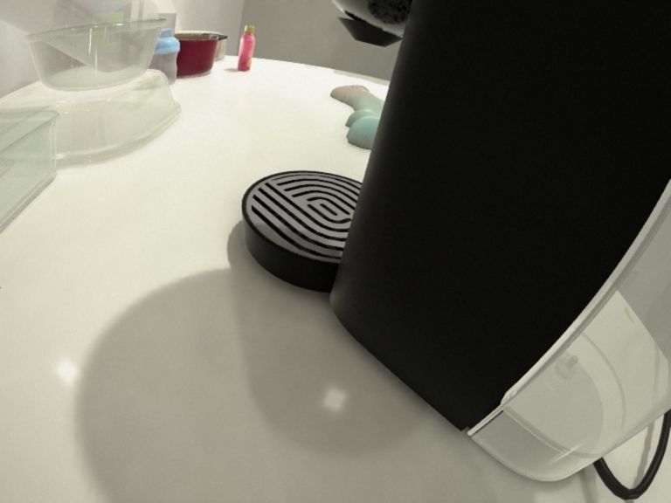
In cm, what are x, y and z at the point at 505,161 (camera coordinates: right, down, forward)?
(4.9, -2.6, 8.7)

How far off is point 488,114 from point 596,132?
3.2 cm

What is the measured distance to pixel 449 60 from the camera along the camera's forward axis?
0.287 ft

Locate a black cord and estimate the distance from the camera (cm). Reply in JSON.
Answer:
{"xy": [663, 441], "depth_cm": 10.2}

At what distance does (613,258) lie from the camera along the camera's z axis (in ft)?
0.233

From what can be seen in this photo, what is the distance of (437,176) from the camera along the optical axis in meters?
0.105

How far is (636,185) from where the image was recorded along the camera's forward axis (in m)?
0.061

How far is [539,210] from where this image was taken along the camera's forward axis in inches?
3.31

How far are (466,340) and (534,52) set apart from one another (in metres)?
0.099

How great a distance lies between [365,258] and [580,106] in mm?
100

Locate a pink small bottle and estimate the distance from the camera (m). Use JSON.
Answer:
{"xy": [244, 53], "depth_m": 0.642}

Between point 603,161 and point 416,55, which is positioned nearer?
point 603,161

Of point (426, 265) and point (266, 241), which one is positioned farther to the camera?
point (266, 241)

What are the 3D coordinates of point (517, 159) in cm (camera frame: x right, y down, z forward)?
(5.2, -2.6, 8.4)

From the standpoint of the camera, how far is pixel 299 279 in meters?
0.181

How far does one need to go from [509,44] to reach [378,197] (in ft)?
0.241

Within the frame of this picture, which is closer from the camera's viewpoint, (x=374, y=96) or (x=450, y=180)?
(x=450, y=180)

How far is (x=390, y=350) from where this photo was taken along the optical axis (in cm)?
14.8

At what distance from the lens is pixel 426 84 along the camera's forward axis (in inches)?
3.80

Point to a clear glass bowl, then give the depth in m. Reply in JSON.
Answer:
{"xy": [51, 53], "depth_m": 0.195}
